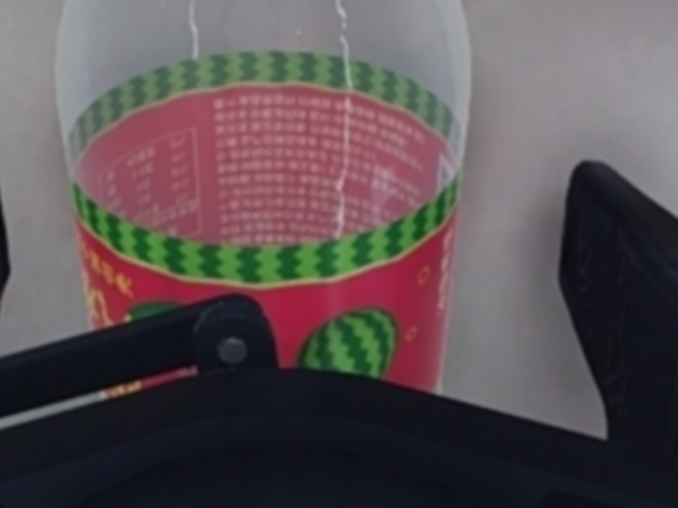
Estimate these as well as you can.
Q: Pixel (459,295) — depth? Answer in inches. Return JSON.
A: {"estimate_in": 9.6}
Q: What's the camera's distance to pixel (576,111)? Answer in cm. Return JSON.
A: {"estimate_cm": 21.9}
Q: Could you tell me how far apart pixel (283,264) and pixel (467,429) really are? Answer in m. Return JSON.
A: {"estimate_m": 0.054}
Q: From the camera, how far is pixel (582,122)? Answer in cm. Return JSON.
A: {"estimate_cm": 22.0}
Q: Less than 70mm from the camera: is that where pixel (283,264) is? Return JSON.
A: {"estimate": false}
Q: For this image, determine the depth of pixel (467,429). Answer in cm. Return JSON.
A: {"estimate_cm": 12.1}
